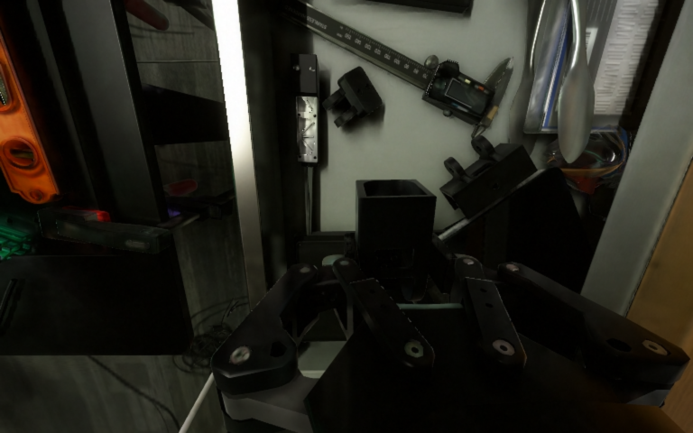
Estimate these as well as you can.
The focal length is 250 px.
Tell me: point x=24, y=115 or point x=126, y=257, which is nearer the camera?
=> point x=24, y=115
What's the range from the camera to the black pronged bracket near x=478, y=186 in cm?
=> approximately 24.3 cm
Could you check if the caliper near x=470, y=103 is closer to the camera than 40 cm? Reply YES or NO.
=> YES
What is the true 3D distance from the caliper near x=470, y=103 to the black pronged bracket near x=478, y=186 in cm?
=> approximately 7.8 cm
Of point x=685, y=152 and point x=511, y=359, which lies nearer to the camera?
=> point x=511, y=359
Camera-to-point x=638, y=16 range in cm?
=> approximately 20.5 cm
